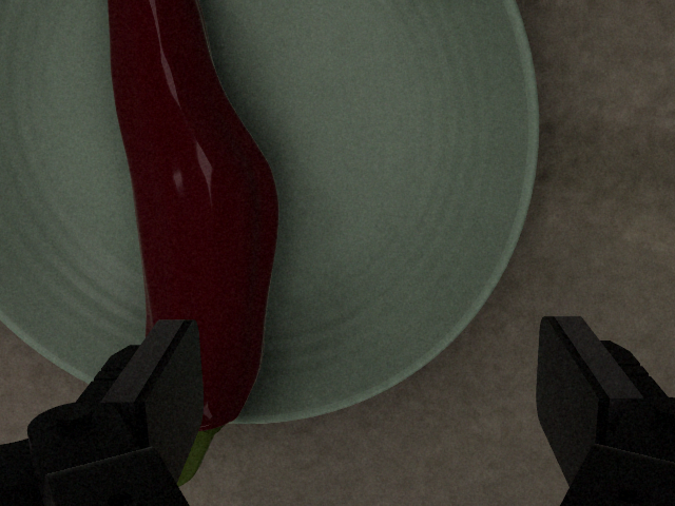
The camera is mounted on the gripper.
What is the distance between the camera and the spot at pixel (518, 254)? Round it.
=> I'd estimate 26 cm.
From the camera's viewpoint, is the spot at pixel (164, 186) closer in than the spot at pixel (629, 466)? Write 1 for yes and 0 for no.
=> 0
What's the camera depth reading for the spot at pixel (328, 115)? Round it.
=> 25 cm, roughly.
